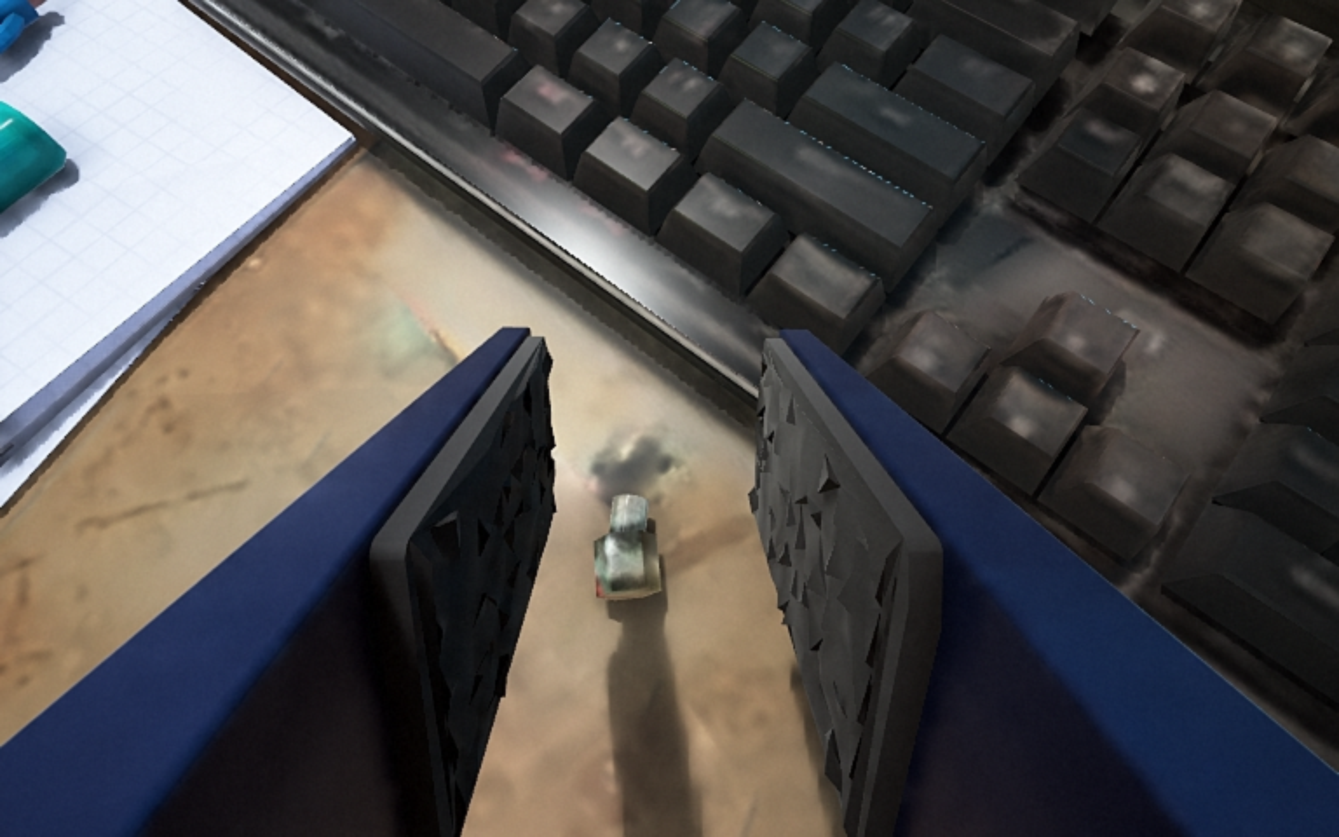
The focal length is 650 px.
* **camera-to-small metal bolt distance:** 11.9 cm
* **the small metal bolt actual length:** 1.9 cm
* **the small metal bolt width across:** 1.2 cm
